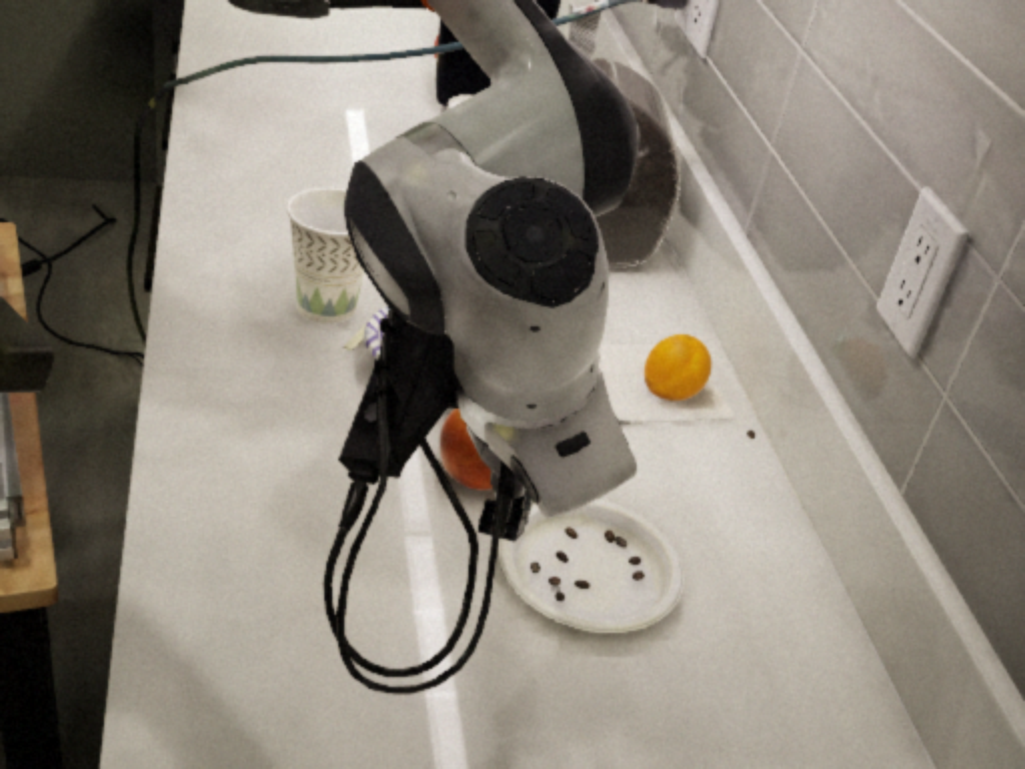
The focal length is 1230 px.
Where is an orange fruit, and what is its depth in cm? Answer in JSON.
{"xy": [669, 373], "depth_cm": 118.6}
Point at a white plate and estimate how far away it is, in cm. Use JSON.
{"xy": [619, 601], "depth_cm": 98.2}
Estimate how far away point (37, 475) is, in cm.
113.0
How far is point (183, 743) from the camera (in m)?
0.819
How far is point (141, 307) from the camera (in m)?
2.679
